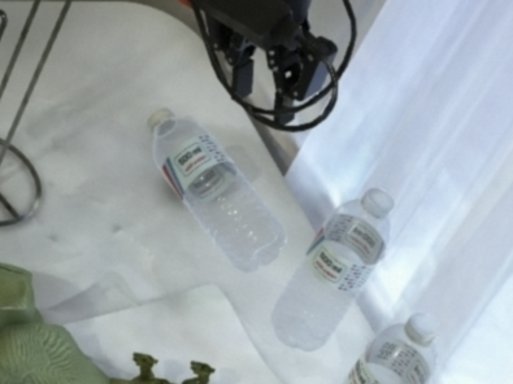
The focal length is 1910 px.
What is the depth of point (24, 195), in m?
1.828
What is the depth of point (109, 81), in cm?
199.4
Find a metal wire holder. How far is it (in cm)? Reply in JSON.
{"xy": [17, 219], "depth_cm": 179.5}
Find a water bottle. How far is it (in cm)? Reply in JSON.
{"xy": [353, 252], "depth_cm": 174.8}
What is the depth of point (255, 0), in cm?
153.1
